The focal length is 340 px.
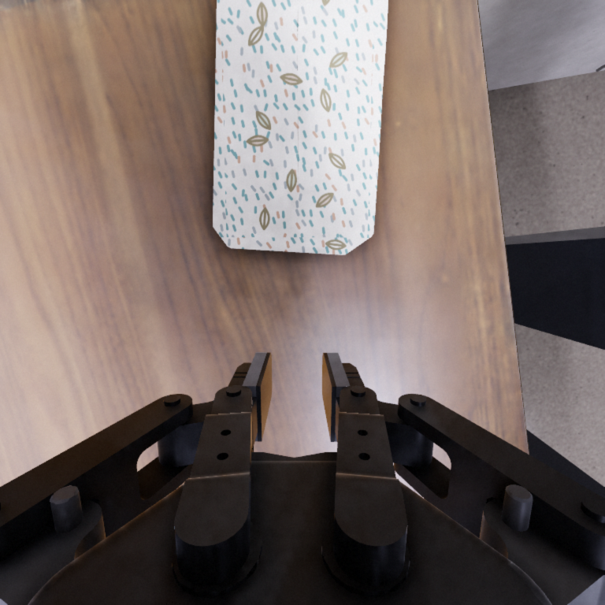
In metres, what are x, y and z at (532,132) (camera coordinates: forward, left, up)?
(1.035, -0.693, 0.510)

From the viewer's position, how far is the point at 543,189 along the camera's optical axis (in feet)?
3.46

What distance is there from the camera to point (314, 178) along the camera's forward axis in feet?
0.62

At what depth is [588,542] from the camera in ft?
0.21

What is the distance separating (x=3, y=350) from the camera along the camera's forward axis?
211mm

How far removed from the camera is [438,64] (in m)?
0.19

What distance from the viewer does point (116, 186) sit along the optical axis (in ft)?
0.66

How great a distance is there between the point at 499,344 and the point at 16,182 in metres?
0.30

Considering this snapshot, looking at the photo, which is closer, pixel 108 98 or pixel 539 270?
pixel 108 98

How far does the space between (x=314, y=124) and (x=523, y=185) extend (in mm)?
1128

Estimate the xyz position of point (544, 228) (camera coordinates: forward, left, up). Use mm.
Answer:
(1071, -754, 232)

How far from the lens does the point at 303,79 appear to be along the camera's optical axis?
18.2 centimetres

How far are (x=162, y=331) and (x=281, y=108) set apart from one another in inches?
5.71

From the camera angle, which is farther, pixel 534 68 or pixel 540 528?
pixel 534 68

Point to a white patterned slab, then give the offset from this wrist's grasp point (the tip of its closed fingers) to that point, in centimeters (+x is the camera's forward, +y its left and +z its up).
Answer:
(295, 201), offset (3.7, 0.2, 9.0)

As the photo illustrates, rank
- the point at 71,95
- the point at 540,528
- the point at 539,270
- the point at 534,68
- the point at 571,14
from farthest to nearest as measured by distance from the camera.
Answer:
the point at 534,68 > the point at 571,14 > the point at 539,270 > the point at 71,95 > the point at 540,528

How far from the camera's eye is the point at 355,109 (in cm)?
18.6

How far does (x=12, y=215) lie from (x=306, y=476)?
22.9cm
